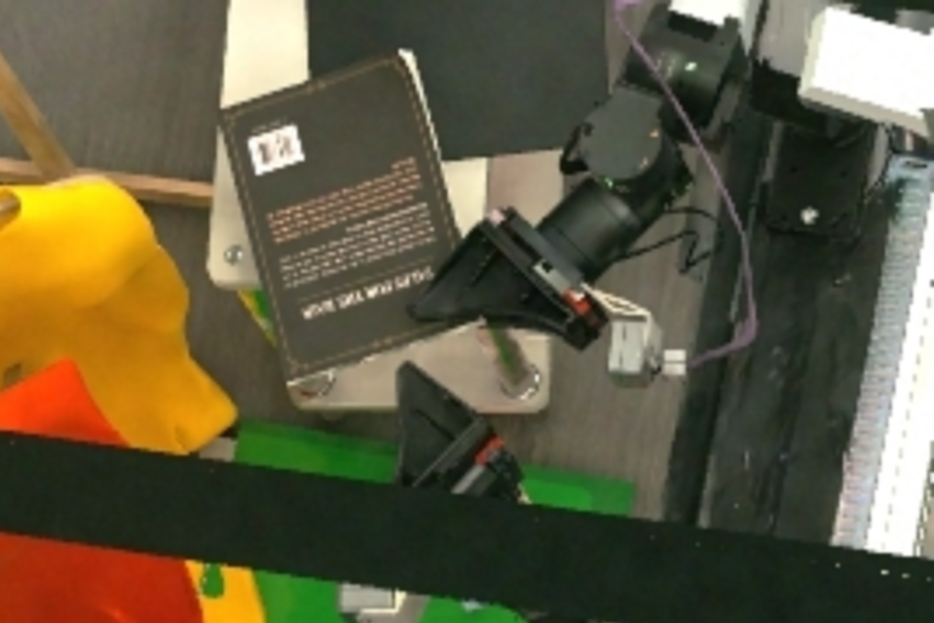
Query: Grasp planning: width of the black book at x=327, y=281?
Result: It's about 0.15 meters across.
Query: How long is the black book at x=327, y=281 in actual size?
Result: Approximately 0.21 meters.
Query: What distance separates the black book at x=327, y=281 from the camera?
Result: It's about 4.00 meters away.
